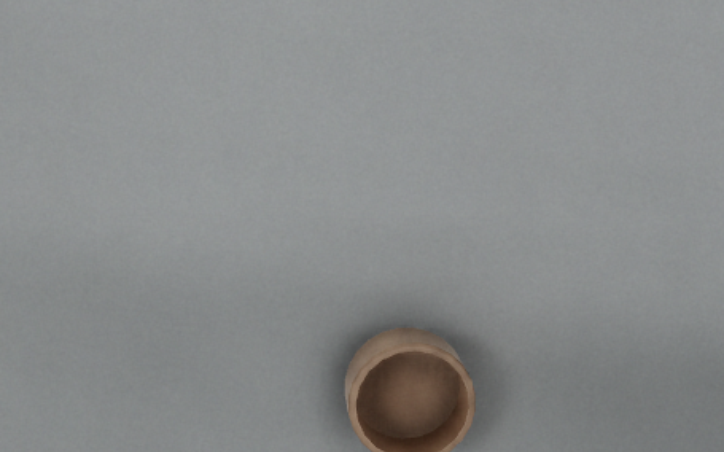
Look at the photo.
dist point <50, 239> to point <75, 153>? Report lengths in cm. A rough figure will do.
Approximately 2 centimeters.
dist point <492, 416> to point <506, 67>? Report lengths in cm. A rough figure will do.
Approximately 9 centimeters.
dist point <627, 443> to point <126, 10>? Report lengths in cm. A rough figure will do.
Approximately 17 centimeters.
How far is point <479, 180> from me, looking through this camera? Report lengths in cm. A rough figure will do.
Approximately 29 centimeters.
